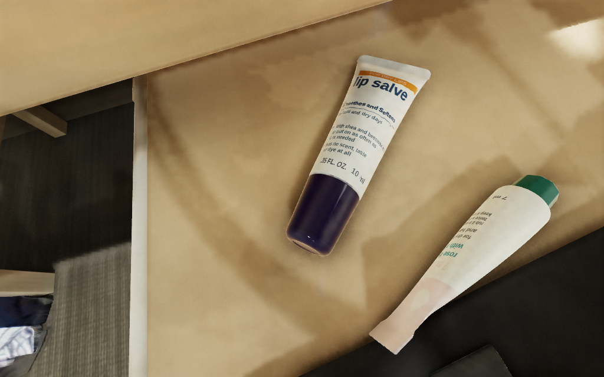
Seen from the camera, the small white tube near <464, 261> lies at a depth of 7.0 centimeters.
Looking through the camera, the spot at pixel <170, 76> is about 13.1 centimeters away.
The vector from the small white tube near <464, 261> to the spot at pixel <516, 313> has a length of 2.5 centimeters.
